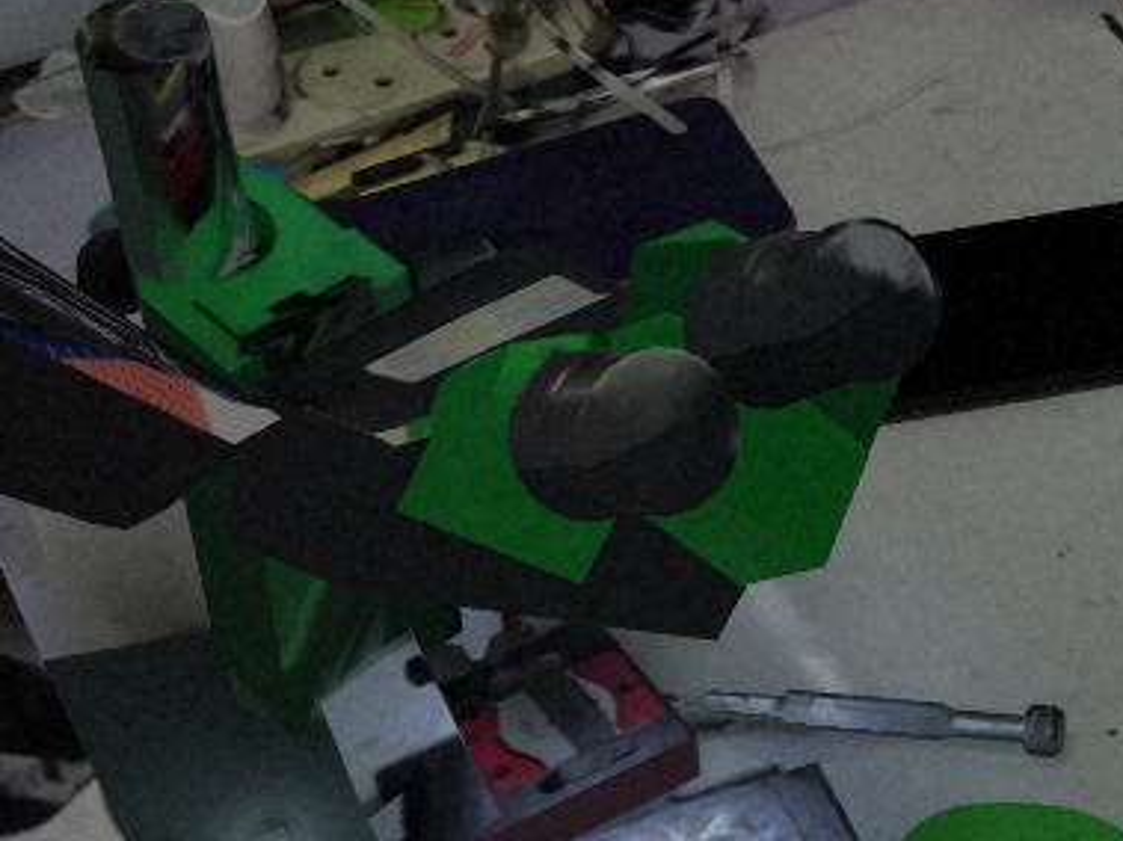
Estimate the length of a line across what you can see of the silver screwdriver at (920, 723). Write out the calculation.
True span ≈ 10.6 cm
Edges: (705, 710), (1063, 732)
Apparent span = sqrt((1063 - 705)^2 + (732 - 710)^2) = 359 px
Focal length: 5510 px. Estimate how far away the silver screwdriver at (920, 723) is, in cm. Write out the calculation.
Depth = focal length * true span / apparent span = 5510 * 10.6 / 359 = 162.7 cm
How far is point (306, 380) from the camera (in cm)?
137.3
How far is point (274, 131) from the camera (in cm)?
177.5
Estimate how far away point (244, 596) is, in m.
1.53
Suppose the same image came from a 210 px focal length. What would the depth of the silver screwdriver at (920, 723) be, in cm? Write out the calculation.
Depth = focal length * true span / apparent span = 210 * 10.6 / 359 = 6.2 cm
